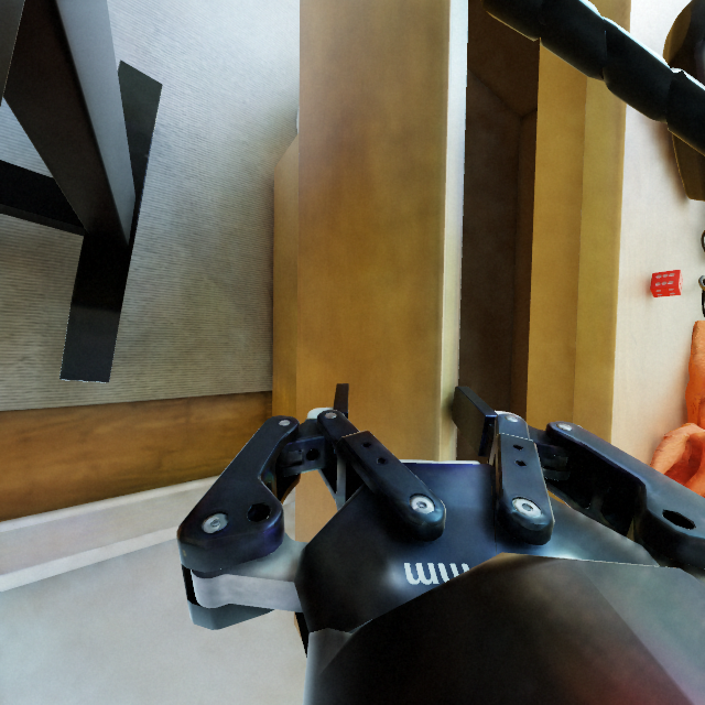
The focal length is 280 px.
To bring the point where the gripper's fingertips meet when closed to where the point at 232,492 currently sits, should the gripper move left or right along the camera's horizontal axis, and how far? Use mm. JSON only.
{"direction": "left", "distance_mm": 60}

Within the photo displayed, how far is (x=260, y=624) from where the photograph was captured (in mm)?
392

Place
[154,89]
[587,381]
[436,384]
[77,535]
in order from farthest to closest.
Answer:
[154,89] → [77,535] → [587,381] → [436,384]

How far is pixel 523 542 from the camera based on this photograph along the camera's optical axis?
0.07 meters

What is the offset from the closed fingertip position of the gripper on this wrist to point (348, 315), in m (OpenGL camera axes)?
(-0.032, 0.058, -0.063)

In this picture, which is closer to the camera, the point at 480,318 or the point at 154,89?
the point at 480,318

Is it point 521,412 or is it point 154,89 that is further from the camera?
point 154,89

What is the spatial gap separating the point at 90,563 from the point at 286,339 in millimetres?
533

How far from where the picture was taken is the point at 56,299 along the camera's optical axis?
0.57 metres

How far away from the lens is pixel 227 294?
2.473ft

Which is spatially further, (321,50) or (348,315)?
(321,50)

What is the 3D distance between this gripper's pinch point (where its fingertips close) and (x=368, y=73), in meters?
0.24

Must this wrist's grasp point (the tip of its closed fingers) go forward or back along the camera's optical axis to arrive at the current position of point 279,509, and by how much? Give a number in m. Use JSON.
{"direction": "back", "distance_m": 0.100}

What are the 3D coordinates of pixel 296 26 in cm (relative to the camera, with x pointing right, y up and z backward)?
(-16.5, 96.5, -83.4)

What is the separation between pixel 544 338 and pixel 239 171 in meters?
0.84

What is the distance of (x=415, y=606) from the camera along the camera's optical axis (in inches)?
1.42

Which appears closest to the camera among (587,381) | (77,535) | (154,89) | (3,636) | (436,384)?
(436,384)

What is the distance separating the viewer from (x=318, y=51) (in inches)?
10.77

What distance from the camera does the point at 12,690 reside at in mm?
312

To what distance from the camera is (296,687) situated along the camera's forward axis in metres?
0.32

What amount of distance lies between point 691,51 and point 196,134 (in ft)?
2.85

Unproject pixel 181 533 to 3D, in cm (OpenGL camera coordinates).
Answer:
(-3.9, -4.1, -6.3)

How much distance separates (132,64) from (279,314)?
0.63 metres

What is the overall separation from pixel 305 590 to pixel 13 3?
0.23 meters

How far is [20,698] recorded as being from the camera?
30.4cm

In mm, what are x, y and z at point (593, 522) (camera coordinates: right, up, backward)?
(62, -44, -72)

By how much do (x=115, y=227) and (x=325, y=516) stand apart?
526 millimetres
